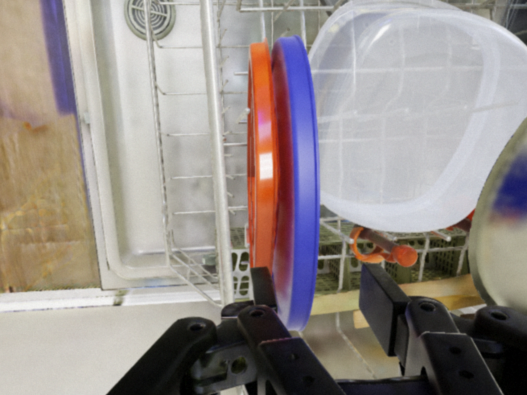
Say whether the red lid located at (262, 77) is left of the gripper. Yes
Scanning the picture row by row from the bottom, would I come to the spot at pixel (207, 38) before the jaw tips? No
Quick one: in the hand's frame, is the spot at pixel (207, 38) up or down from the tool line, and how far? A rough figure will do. Up: 10 centimeters
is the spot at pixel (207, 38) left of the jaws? Yes
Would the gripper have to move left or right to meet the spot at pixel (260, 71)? Left
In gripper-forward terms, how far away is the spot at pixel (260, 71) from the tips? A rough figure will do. 10 centimeters
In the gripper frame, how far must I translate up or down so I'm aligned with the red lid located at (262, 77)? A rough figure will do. Up: 9 centimeters
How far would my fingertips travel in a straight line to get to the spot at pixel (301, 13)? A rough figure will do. 26 centimeters
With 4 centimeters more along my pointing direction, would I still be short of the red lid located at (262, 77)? Yes
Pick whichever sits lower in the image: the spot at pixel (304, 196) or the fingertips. The fingertips
